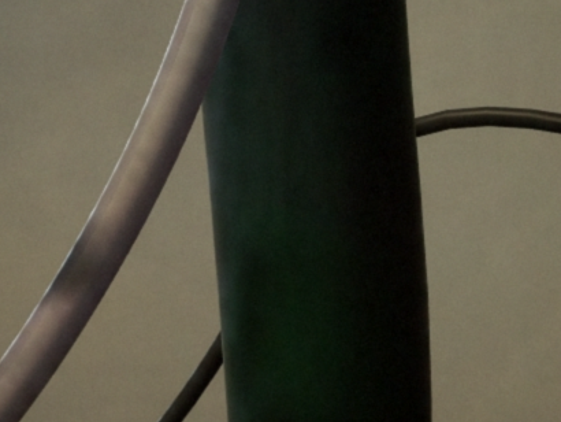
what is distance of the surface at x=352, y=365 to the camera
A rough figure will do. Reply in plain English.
The estimated depth of the surface at x=352, y=365 from the camera is 0.39 m.
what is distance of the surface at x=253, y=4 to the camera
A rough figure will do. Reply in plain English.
The estimated depth of the surface at x=253, y=4 from the camera is 0.37 m.
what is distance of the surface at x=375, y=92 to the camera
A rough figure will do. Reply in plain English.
The estimated depth of the surface at x=375, y=92 from the camera is 0.38 m.
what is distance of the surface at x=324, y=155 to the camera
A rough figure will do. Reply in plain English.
The estimated depth of the surface at x=324, y=155 from the camera is 0.38 m.
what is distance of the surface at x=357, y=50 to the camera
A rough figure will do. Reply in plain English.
The estimated depth of the surface at x=357, y=50 from the camera is 0.38 m.
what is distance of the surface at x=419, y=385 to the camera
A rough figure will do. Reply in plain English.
The estimated depth of the surface at x=419, y=385 from the camera is 0.39 m.
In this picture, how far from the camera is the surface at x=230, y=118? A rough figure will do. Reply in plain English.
From the lens, the surface at x=230, y=118 is about 0.38 m away.
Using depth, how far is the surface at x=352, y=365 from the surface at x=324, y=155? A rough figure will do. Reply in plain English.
The surface at x=352, y=365 and the surface at x=324, y=155 are 0.03 m apart.
